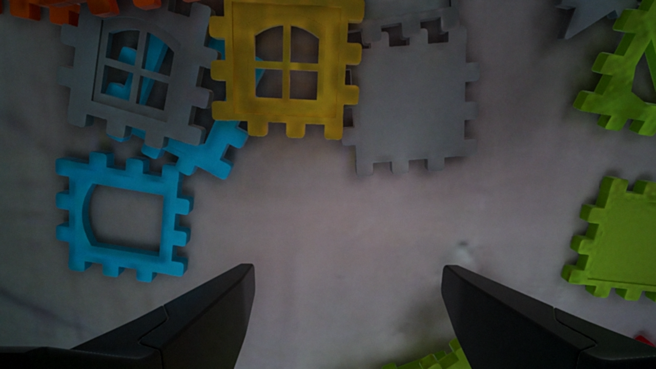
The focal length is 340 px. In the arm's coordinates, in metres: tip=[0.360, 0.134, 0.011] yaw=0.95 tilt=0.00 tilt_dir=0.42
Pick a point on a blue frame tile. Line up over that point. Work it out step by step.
Blue frame tile: at (82, 178)
Spot straight below the gripper: (342, 232)
Offset right in the image ~ -0.106 m
Offset up in the image ~ 0.024 m
Image right, in the arm's axes = (cos(yaw), sin(yaw)) = (cos(0.95), sin(0.95)) = (0.582, 0.813)
Image up, in the arm's axes = (-sin(yaw), cos(yaw)) = (-0.813, 0.582)
Move = offset right * image right + offset up * image up = -0.106 * (0.582, 0.813) + 0.024 * (-0.813, 0.582) = (-0.081, -0.072) m
New position = tip + move = (0.360, 0.134) + (-0.081, -0.072) = (0.279, 0.062) m
Length of the move = sqrt((-0.081)**2 + (-0.072)**2) = 0.108 m
Lined up to begin with (within 0.02 m)? 0.108 >= 0.02, so no
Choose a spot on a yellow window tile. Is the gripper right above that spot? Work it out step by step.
Yellow window tile: at (330, 92)
Spot straight below the gripper: (342, 232)
Offset right in the image ~ -0.007 m
Offset up in the image ~ 0.059 m
Image right, in the arm's axes = (cos(yaw), sin(yaw)) = (cos(0.95), sin(0.95)) = (0.582, 0.813)
Image up, in the arm's axes = (-sin(yaw), cos(yaw)) = (-0.813, 0.582)
Move = offset right * image right + offset up * image up = -0.007 * (0.582, 0.813) + 0.059 * (-0.813, 0.582) = (-0.052, 0.029) m
New position = tip + move = (0.360, 0.134) + (-0.052, 0.029) = (0.308, 0.163) m
Length of the move = sqrt((-0.052)**2 + 0.029**2) = 0.060 m
Lined up (within 0.02 m)? 0.060 >= 0.02, so no
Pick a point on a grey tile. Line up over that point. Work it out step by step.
Grey tile: at (193, 60)
Spot straight below the gripper: (342, 232)
Offset right in the image ~ -0.056 m
Offset up in the image ~ 0.069 m
Image right, in the arm's axes = (cos(yaw), sin(yaw)) = (cos(0.95), sin(0.95)) = (0.582, 0.813)
Image up, in the arm's axes = (-sin(yaw), cos(yaw)) = (-0.813, 0.582)
Move = offset right * image right + offset up * image up = -0.056 * (0.582, 0.813) + 0.069 * (-0.813, 0.582) = (-0.089, -0.005) m
New position = tip + move = (0.360, 0.134) + (-0.089, -0.005) = (0.271, 0.129) m
Length of the move = sqrt((-0.089)**2 + (-0.005)**2) = 0.089 m
Lined up to begin with (within 0.02 m)? 0.089 >= 0.02, so no
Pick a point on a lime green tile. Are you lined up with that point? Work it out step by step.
Lime green tile: at (611, 242)
Spot straight below the gripper: (342, 232)
Offset right in the image ~ 0.117 m
Offset up in the image ~ -0.001 m
Image right, in the arm's axes = (cos(yaw), sin(yaw)) = (cos(0.95), sin(0.95)) = (0.582, 0.813)
Image up, in the arm's axes = (-sin(yaw), cos(yaw)) = (-0.813, 0.582)
Move = offset right * image right + offset up * image up = 0.117 * (0.582, 0.813) + (-0.001) * (-0.813, 0.582) = (0.069, 0.095) m
New position = tip + move = (0.360, 0.134) + (0.069, 0.095) = (0.429, 0.229) m
Length of the move = sqrt(0.069**2 + 0.095**2) = 0.117 m
Lined up (within 0.02 m)? 0.117 >= 0.02, so no
